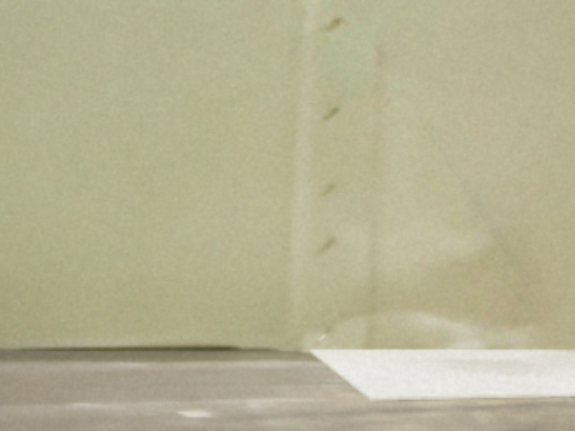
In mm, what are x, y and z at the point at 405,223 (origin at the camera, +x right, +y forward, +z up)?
(84, 515, -6)

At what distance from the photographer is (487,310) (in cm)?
51.7

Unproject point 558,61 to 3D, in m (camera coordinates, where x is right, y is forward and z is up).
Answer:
(0.208, 0.549, 0.118)

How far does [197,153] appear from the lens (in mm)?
497

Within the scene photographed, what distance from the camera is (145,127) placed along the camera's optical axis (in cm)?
49.4

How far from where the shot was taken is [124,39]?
49.7 cm

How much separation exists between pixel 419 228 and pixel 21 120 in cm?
27.6

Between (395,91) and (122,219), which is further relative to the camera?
(395,91)

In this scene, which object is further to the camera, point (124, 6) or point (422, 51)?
point (422, 51)

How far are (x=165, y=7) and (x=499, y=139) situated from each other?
10.10 inches

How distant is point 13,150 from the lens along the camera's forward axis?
1.571 ft

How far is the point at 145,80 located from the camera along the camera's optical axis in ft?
1.629

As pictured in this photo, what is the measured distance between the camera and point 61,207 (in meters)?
0.480

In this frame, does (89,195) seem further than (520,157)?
No

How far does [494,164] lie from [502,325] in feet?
0.385

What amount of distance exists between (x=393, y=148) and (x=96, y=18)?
0.221m

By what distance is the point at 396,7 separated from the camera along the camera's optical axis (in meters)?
0.532

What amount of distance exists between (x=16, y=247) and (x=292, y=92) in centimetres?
20.7

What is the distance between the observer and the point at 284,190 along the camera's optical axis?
50.4 centimetres

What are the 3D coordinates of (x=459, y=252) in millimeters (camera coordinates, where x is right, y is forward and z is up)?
(123, 519, -27)

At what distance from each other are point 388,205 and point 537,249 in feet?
0.386
